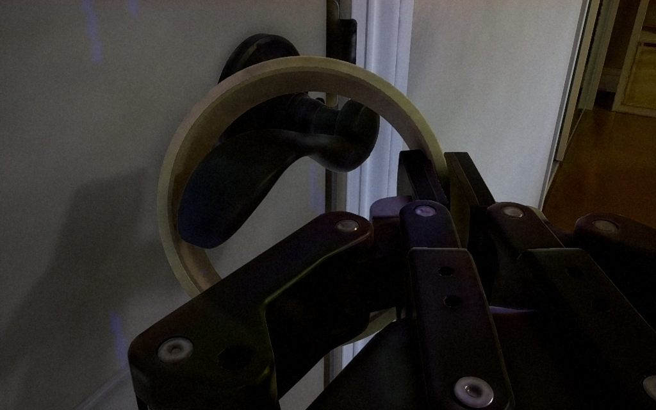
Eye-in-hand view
Comparing how far the spot at <571, 404> and the spot at <21, 332> are from the camera, the nearer is the spot at <571, 404>.
The estimated distance from the spot at <437, 71> to the spot at <449, 84> is 4.6 cm.
The distance from the camera to the spot at <224, 315> is 9.3 cm.
